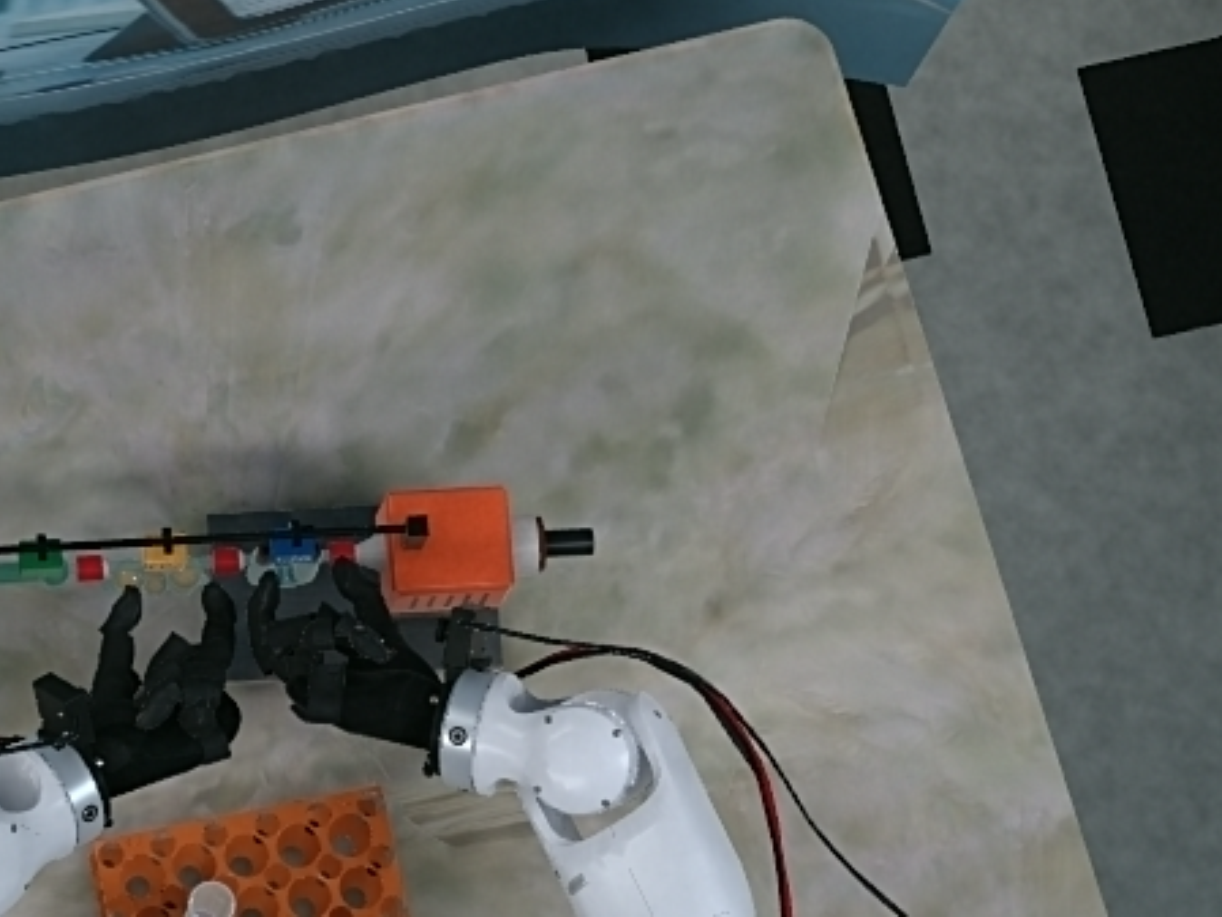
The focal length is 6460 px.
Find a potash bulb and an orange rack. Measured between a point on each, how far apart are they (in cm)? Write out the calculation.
Potash bulb: pixel (172, 570), depth: about 438.9 cm
Orange rack: pixel (123, 869), depth: about 445.8 cm
Gap across the image: about 21.3 cm
Depth gap = 445.8 - 438.9 = 6.9 cm
Total distance = sqrt(gap across the image^2 + depth gap^2) = sqrt(21.3^2 + 6.9^2) = 22.4 cm
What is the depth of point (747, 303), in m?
4.610
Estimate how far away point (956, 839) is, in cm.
452.6
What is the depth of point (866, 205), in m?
4.636
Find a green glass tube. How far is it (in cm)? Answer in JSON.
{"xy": [44, 570], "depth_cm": 431.9}
